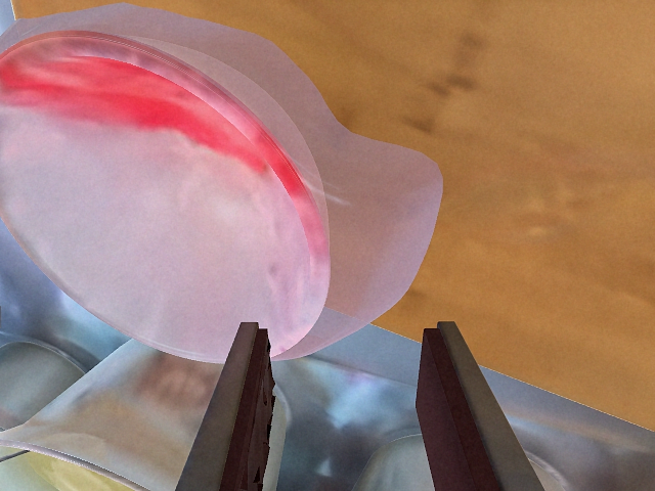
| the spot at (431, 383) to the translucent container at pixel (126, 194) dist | 17 centimetres |
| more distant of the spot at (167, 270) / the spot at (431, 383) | The spot at (167, 270) |
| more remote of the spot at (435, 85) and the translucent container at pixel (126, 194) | The translucent container at pixel (126, 194) |
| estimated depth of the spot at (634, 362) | 22 centimetres |
